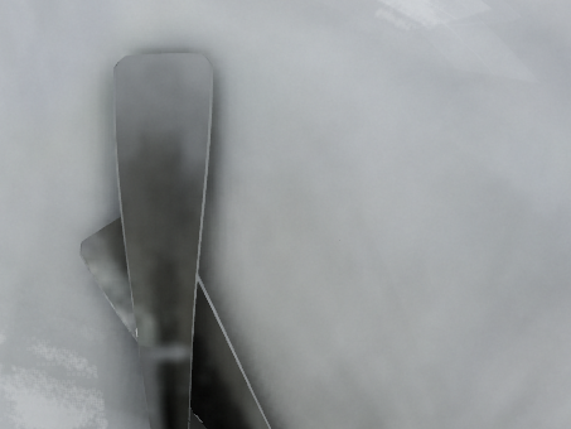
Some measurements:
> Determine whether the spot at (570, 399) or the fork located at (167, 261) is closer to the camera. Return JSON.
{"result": "fork located at (167, 261)"}
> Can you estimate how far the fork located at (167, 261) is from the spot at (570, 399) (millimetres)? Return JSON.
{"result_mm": 157}
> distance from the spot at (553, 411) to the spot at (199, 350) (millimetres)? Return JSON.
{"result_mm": 137}
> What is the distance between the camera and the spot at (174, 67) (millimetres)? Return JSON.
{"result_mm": 80}
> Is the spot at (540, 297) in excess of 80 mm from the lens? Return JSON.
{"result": true}
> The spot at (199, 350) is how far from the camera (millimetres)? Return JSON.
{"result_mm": 82}
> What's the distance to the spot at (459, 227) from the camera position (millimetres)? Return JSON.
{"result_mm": 99}
